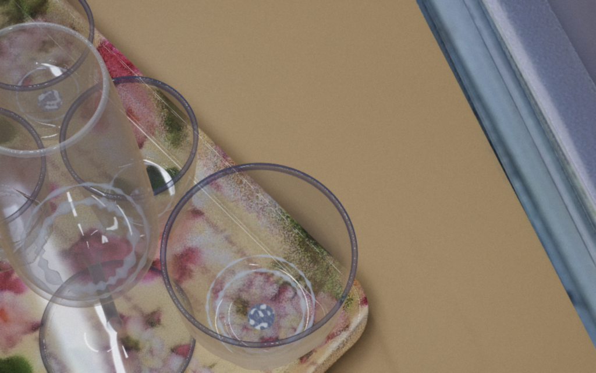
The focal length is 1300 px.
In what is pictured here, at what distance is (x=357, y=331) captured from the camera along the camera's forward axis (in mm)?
618

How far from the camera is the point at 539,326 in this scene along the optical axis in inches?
25.16

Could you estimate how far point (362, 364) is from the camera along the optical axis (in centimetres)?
63.0

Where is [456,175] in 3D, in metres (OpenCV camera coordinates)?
(0.082, -0.006, 0.673)

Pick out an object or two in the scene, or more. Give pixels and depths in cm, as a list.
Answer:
- wide clear tumbler [267, 225]: 61.0 cm

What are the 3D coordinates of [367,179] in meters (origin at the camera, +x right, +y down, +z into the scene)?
(0.036, -0.004, 0.671)

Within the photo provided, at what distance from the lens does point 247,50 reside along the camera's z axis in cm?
70.2

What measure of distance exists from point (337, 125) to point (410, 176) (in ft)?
0.157

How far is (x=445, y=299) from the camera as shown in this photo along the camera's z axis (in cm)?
64.4

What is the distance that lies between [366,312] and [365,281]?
0.094 feet

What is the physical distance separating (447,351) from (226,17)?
220 mm

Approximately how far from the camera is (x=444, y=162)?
26.61 inches

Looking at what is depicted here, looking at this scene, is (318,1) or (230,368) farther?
(318,1)

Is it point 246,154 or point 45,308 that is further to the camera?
point 246,154

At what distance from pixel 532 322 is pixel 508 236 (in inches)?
1.83

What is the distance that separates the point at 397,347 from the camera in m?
0.633

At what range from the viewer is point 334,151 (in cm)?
67.7
